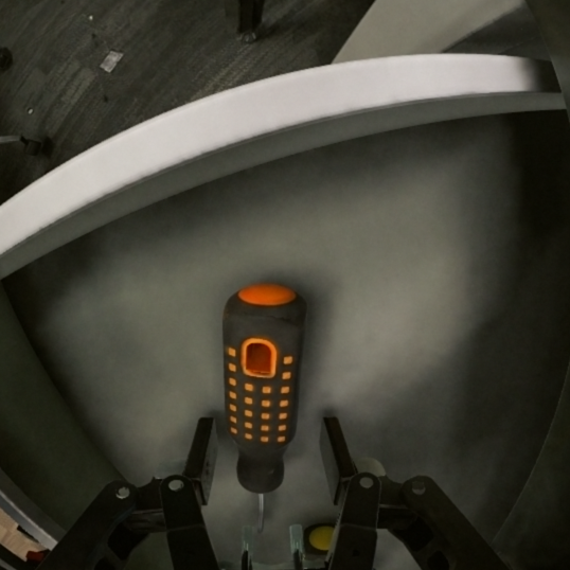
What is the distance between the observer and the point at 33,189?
43 mm

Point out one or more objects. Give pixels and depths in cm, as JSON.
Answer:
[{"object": "rolling stool", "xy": [34, 148], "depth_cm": 57.7}]

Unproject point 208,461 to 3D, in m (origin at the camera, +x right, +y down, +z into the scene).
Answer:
(-0.030, 0.072, 0.106)

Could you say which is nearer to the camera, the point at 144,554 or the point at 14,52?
the point at 144,554

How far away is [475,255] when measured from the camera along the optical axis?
125 millimetres

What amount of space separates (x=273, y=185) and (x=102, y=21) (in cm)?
98.3

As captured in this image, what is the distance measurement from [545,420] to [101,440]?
13.58 inches

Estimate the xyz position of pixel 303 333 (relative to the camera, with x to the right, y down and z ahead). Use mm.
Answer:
(6, 16, 98)

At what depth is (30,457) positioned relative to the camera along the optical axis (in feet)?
0.28

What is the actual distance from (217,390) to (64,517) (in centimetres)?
10.4

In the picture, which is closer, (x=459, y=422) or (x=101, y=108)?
(x=459, y=422)

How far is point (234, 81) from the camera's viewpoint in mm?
649

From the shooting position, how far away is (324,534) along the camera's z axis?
16.2 centimetres

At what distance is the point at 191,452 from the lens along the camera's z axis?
0.335 feet

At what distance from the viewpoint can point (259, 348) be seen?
112 millimetres

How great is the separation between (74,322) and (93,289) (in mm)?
21

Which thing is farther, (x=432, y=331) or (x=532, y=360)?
(x=532, y=360)

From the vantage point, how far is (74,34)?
51.9 centimetres
